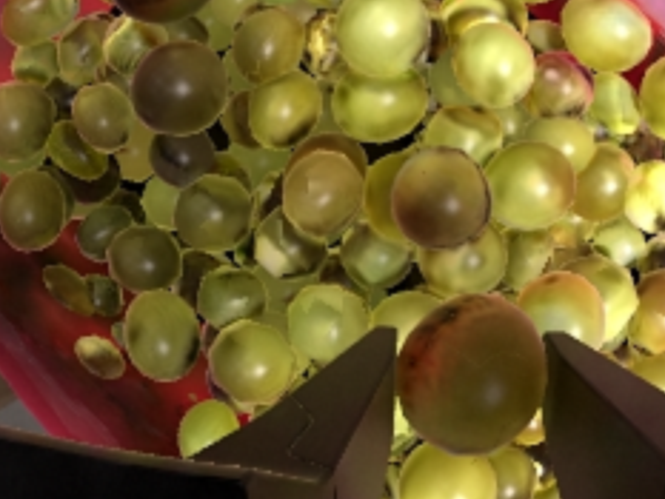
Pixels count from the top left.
Quick check: width of the round fruit at (472,372), in inches? Answer in a sentence.
The breadth of the round fruit at (472,372) is about 1.0 inches.
From the camera, how far is the round fruit at (472,372), in inches? Answer in a sentence.
The distance between the lens and the round fruit at (472,372) is 3.5 inches.
